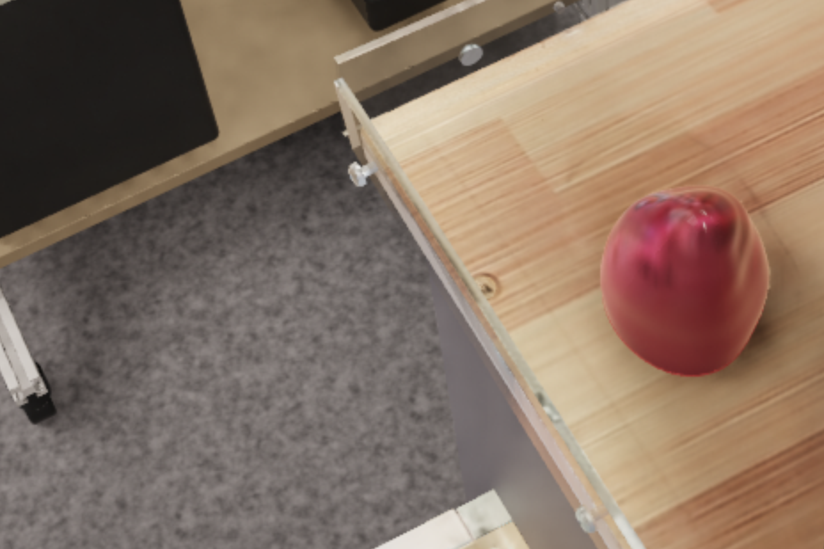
<question>Edge to edge, how wide is the red toy? Round it.</question>
<answer>4 centimetres</answer>
